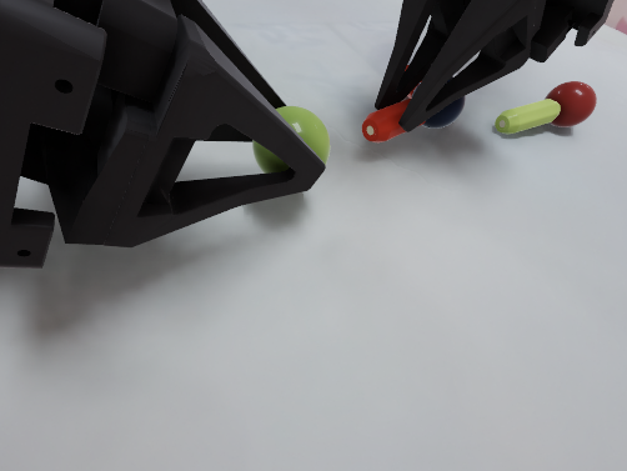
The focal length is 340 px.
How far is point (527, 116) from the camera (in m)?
0.249
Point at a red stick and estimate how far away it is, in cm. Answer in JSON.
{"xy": [384, 120], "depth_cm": 19.1}
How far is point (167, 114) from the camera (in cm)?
7.9
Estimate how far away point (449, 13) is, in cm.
19.0
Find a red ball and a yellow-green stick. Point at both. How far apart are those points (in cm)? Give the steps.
Red ball: pixel (575, 110), depth ≈ 25.7 cm
Yellow-green stick: pixel (535, 110), depth ≈ 25.1 cm
Difference in the image plane ≈ 3.4 cm
Depth difference = 25.7 − 25.1 = 0.6 cm
Distance = √(difference in the image plane² + depth difference²) = √(3.4² + 0.6²) = 3.5 cm
